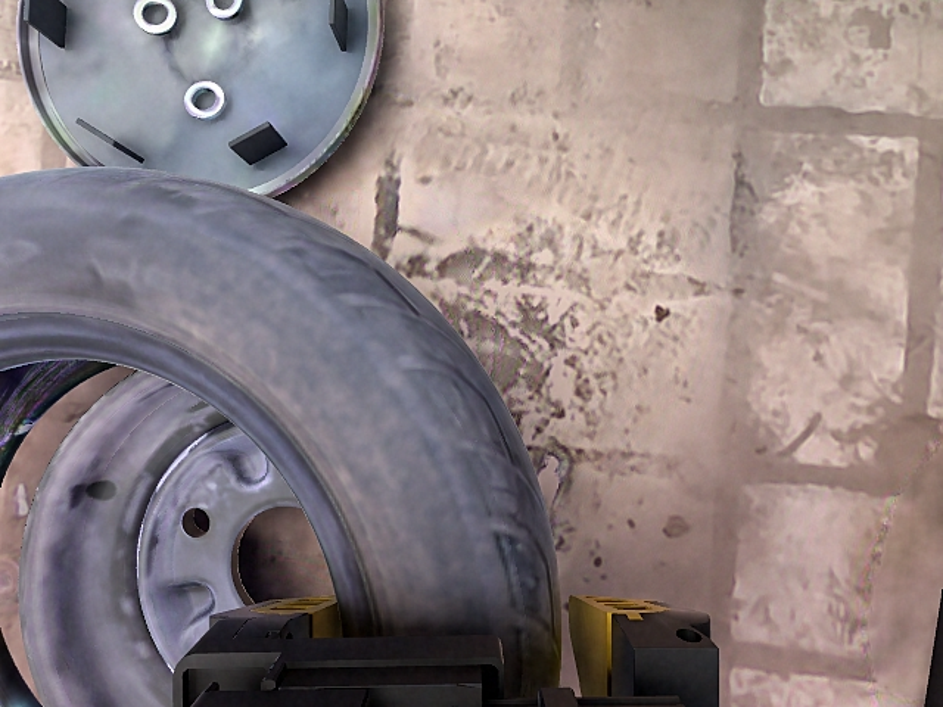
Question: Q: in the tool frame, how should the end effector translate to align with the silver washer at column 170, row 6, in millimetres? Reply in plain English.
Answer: For a straight-on approach to the silver washer at column 170, row 6, shift the end effector 170 mm left and 301 mm up.

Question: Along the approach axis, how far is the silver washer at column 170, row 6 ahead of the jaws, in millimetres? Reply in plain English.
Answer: Projected onto the approach axis, the distance from the fingertips to the silver washer at column 170, row 6 comes to 85 mm.

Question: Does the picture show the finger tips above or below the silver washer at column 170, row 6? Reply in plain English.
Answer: In the picture, the finger tips are below the silver washer at column 170, row 6.

